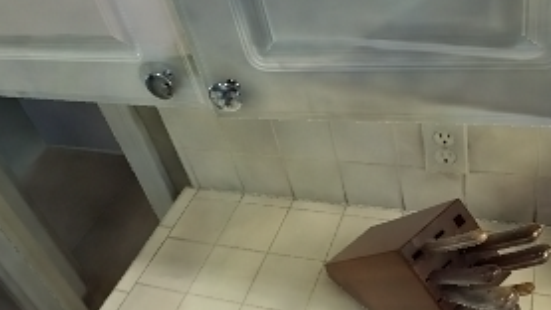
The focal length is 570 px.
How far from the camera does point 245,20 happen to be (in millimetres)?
478

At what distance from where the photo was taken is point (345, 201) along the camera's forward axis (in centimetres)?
107.5

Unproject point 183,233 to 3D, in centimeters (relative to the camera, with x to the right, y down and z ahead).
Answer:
(-17.5, 15.2, 112.8)

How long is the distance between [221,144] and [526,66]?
2.434 ft

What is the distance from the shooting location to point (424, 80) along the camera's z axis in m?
0.455

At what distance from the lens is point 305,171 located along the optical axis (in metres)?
1.061

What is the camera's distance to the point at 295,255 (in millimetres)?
1015

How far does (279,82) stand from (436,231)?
31.4 centimetres

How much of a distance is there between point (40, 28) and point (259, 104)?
256 millimetres

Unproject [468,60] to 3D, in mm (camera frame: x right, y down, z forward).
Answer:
(152, -74, 432)

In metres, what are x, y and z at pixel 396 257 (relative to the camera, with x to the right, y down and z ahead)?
(0.150, 0.124, 0.690)

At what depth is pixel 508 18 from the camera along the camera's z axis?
395 mm

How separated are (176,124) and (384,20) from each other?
2.410 ft

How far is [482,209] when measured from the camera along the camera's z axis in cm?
95.4

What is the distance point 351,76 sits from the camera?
1.564 ft

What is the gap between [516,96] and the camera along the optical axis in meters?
0.436
